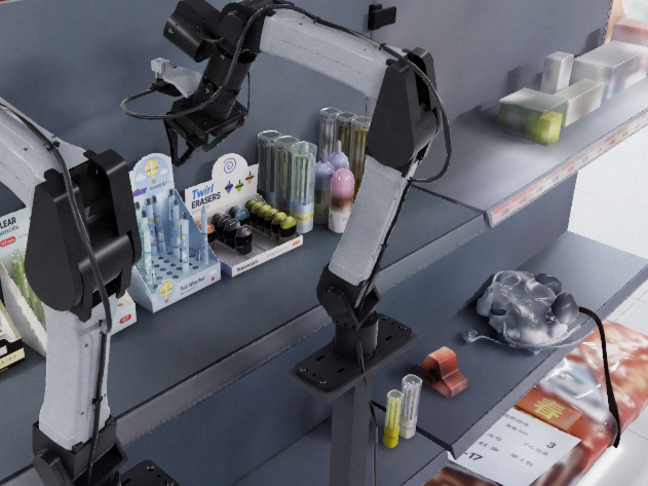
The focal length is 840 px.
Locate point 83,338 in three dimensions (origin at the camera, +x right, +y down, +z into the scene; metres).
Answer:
(-0.229, 0.091, 0.786)

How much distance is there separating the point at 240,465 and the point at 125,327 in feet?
2.340

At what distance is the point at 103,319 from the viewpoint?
0.797m

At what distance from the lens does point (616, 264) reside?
2847 mm

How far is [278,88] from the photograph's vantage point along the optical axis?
5.329 ft

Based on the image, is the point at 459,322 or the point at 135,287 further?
the point at 459,322

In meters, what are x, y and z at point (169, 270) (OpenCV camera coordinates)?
(-0.265, 0.048, 1.428)

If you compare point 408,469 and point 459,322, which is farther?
point 459,322

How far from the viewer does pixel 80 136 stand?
4.321 feet

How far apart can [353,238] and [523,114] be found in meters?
1.084

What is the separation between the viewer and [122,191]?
75.3 centimetres

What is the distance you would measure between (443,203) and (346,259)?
0.663 meters

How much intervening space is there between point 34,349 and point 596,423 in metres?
1.868

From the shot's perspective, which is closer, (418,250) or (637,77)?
(418,250)

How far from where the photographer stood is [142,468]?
1.033 m

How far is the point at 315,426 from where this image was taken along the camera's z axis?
2101 mm

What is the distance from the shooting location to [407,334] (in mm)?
1297
